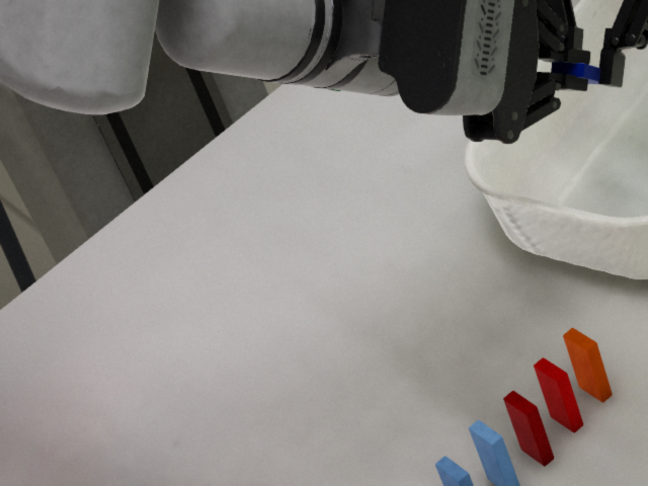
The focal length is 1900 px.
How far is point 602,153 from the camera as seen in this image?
1178 mm

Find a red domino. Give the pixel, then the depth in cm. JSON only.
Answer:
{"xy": [523, 429], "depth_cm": 100.1}

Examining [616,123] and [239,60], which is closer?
[239,60]

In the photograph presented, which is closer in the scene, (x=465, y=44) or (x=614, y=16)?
(x=465, y=44)

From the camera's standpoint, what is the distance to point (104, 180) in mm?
1487

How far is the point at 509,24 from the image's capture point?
855 millimetres

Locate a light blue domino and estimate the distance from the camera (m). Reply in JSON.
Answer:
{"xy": [494, 465], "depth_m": 0.993}

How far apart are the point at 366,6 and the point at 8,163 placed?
2.494 ft

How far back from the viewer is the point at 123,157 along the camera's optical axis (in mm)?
1486

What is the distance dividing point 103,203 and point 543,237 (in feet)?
1.627

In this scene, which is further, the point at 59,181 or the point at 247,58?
the point at 59,181

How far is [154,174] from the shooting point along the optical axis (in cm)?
151.1

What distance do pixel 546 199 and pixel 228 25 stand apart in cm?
37.9

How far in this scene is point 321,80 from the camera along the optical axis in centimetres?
89.7

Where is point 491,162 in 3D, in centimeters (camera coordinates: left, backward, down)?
(-10.1, -114.5, -4.9)

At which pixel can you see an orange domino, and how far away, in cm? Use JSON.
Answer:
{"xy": [590, 361], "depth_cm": 101.1}

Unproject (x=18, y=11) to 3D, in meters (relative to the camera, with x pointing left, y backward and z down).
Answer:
(0.129, -0.800, -0.098)

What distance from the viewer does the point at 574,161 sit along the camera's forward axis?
1.180 meters

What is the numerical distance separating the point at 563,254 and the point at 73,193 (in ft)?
1.655

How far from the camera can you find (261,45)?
2.795 ft
